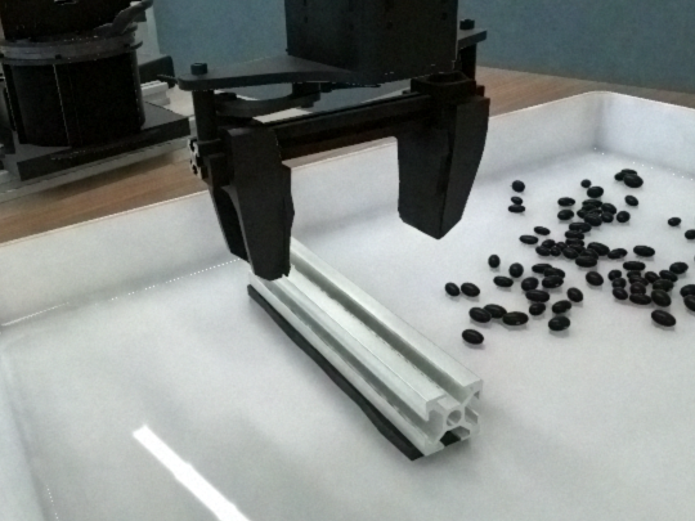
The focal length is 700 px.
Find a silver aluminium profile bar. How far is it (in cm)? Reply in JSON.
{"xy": [362, 349], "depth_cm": 21.9}
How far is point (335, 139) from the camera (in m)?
0.21
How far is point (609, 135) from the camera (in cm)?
41.5
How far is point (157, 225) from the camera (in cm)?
32.1
